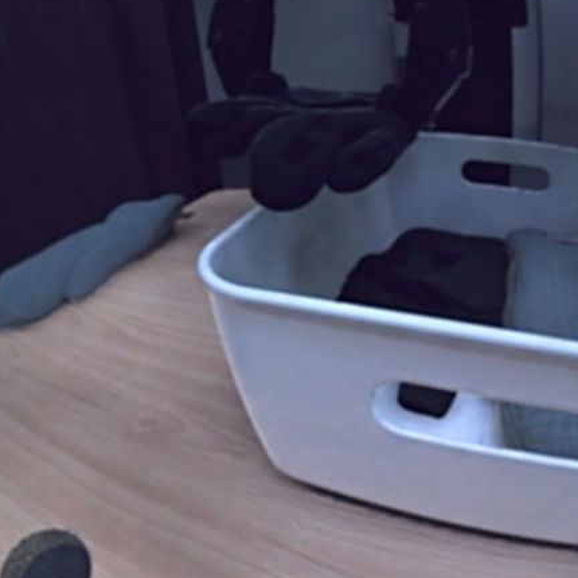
Q1. the surface at (440,546) further from lens than the grey mitten seen at (54,272)
A1. no

Q2. Determine whether the surface at (272,261) is positioned at a distance of less than 40 centimeters from the camera.
A2. yes

Q3. Along the viewing direction, how far away is the surface at (143,444)?
A3. 19.8 centimeters

